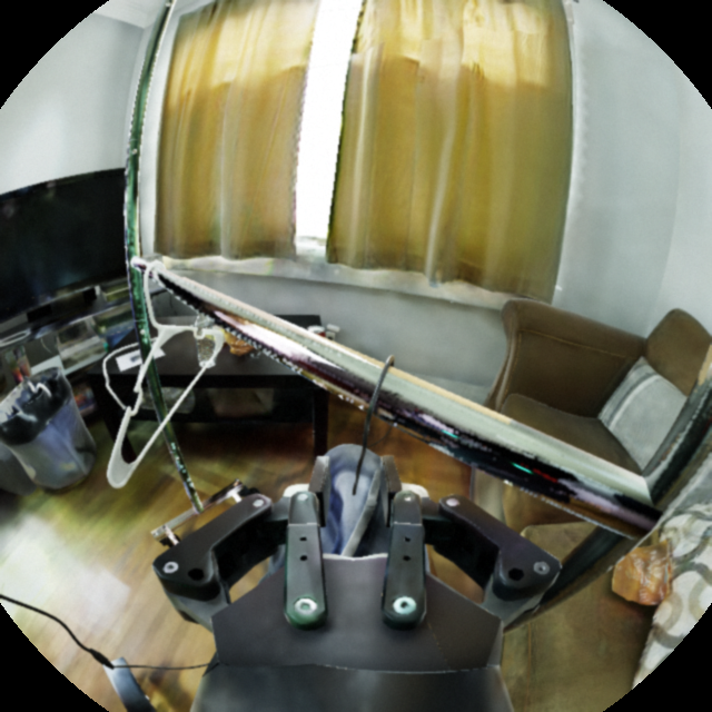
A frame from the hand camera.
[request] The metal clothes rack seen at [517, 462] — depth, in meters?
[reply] 0.091 m.
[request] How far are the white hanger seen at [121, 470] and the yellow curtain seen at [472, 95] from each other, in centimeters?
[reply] 139.6 cm.
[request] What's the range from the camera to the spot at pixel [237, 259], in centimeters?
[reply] 123.3 cm.
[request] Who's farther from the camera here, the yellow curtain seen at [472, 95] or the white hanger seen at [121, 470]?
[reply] The yellow curtain.
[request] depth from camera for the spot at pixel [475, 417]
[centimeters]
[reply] 10.4 cm.
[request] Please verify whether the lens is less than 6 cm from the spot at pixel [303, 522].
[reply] No.
